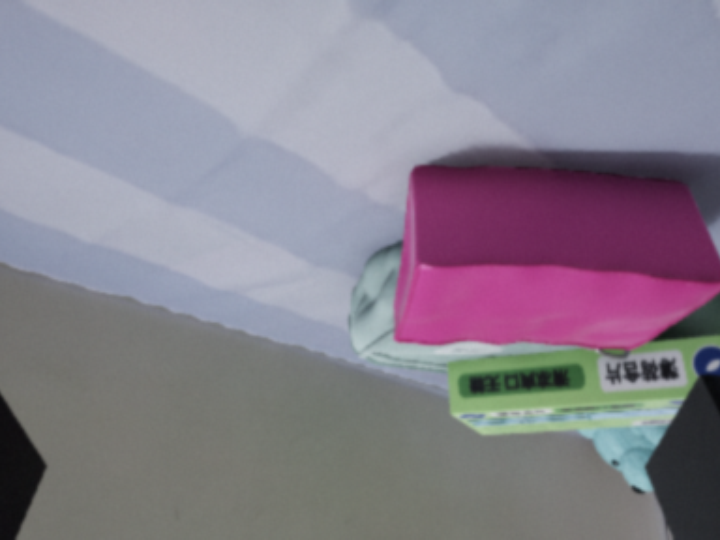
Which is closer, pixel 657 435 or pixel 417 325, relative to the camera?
pixel 417 325

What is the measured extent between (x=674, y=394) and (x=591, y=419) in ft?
0.173

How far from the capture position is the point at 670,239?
19.8cm

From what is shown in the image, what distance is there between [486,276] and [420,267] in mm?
22

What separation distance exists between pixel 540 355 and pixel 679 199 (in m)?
0.098

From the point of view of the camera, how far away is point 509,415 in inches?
11.47

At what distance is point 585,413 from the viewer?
0.288 meters

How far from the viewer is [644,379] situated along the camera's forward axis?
26.4 cm

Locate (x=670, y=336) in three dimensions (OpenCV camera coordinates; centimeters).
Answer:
(13.9, 3.0, 28.2)

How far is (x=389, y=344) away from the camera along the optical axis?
0.267 meters

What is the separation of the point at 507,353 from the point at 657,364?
0.204 feet

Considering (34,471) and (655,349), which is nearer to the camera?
(34,471)

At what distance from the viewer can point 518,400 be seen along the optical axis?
27.9 cm

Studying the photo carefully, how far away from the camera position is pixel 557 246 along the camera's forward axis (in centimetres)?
19.2

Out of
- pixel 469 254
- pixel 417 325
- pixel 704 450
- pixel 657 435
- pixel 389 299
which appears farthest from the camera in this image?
pixel 657 435

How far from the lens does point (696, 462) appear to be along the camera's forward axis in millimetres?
96

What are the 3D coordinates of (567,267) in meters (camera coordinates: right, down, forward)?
(0.062, -0.001, 0.187)

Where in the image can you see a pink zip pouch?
(516, 287)
